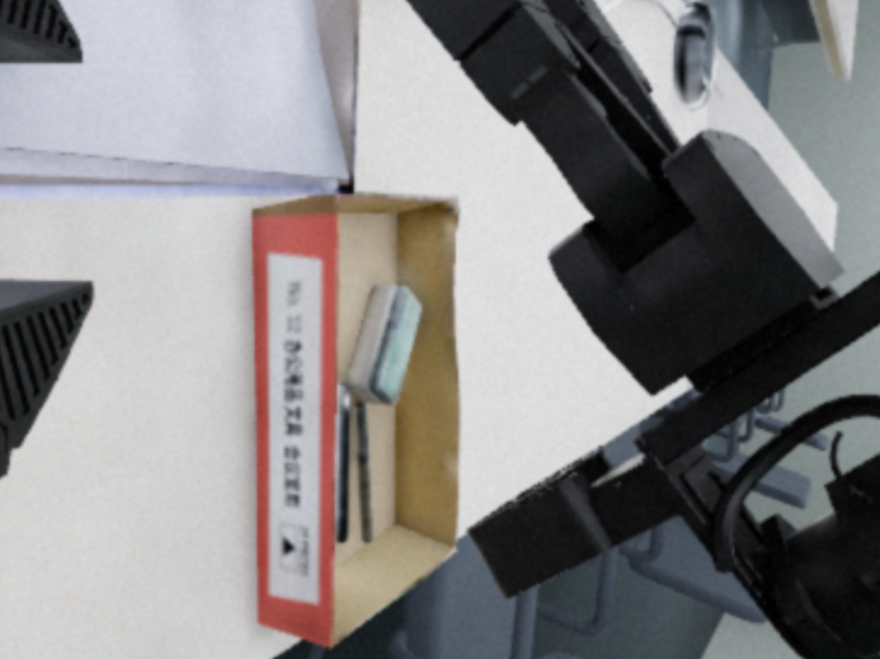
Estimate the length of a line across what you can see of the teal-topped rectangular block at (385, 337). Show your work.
Actual size ≈ 10.4 cm
Opposite edges: (369, 402), (398, 286)
Size in the image = √((398 − 369)² + (402 − 286)²) = 120 px
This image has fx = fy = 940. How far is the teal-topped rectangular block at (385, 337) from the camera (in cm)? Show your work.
Depth = focal length × actual size ÷ size in the image = 940 × 10.4 ÷ 120 = 81.5 cm
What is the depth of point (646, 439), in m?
0.29
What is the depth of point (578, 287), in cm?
26.6
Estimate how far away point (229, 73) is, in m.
0.28
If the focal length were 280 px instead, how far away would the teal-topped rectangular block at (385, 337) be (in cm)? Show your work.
Depth = focal length × actual size ÷ size in the image = 280 × 10.4 ÷ 120 = 24.3 cm
